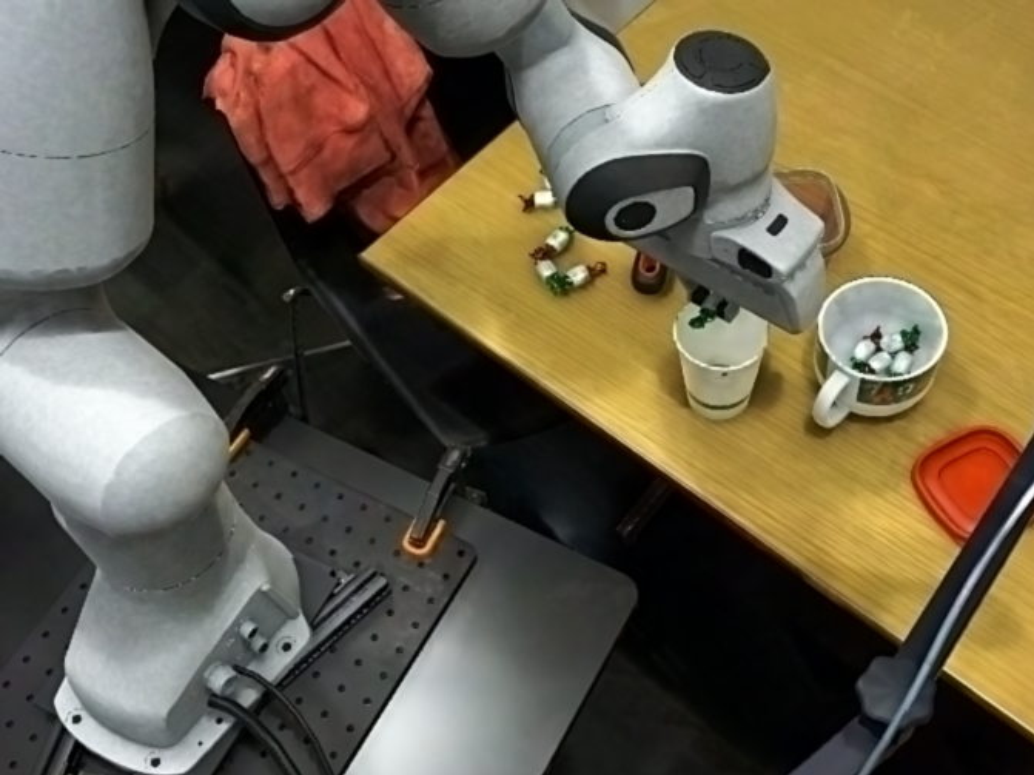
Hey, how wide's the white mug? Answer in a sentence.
That'd be about 12 cm.
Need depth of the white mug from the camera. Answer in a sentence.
It's roughly 127 cm from the lens.
